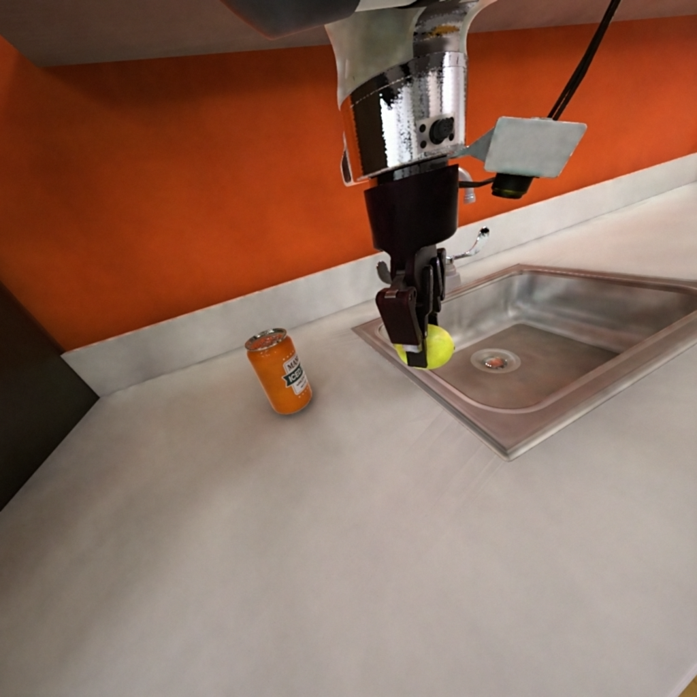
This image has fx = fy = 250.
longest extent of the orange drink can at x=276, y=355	4 inches
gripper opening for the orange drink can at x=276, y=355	2 inches
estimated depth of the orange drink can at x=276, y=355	11 inches
